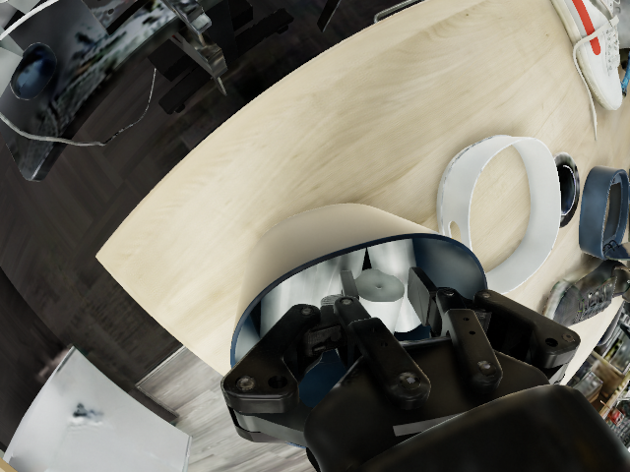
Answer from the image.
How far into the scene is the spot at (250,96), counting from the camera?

~36.2 inches

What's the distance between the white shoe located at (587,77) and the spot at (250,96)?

~38.8 inches

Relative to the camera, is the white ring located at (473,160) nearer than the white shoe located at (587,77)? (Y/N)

Y

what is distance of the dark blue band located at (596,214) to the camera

~9.2 inches

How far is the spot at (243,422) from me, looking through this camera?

~2.9 inches

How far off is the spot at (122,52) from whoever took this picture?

~6.0 inches

